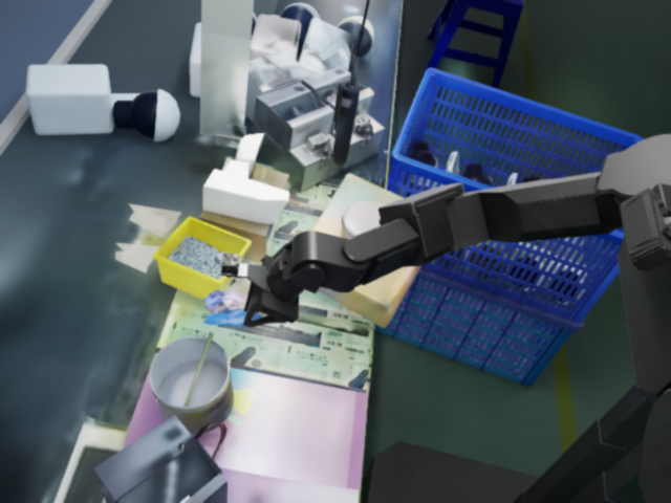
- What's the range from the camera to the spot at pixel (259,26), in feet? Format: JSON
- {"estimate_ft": 5.6}
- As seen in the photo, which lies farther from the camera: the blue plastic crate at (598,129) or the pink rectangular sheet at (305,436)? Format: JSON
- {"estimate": "blue plastic crate"}
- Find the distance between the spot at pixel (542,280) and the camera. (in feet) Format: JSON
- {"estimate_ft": 6.1}
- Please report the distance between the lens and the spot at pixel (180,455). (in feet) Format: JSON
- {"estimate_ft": 2.9}
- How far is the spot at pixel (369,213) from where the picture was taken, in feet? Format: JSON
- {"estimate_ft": 4.3}
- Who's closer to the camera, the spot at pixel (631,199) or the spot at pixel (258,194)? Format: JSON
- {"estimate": "spot at pixel (631,199)"}
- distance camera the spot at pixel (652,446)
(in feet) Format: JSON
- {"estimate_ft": 2.1}
